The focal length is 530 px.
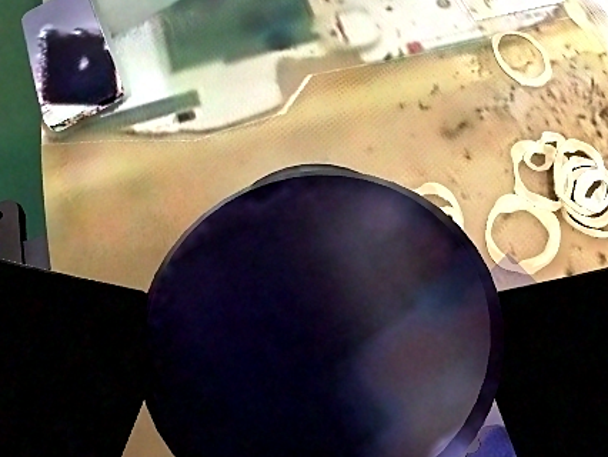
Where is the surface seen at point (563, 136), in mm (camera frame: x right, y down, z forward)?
(157, -53, 288)

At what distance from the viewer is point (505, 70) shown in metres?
0.312

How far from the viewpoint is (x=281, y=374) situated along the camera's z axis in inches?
2.96

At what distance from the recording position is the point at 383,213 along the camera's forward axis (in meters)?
0.085

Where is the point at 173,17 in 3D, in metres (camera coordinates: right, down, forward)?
(-0.093, -0.146, 0.341)

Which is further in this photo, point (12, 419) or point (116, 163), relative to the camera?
point (116, 163)

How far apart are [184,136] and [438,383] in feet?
0.868

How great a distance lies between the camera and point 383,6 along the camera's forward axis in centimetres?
33.8

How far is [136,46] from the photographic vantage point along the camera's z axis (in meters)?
0.334

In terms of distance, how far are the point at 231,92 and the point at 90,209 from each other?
0.368ft

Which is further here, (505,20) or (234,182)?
(505,20)

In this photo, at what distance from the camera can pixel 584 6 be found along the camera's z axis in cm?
33.6

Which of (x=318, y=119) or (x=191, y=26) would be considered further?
(x=191, y=26)

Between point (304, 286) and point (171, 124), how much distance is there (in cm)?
25.4

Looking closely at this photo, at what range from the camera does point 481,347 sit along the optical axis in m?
0.072

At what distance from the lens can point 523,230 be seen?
0.912 ft

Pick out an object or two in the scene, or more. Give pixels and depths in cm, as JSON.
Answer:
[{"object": "small rectangular block", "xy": [54, 44], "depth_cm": 32.5}, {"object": "black disc", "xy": [351, 410], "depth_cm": 7.1}, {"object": "cream ring", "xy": [504, 204], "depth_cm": 28.1}]
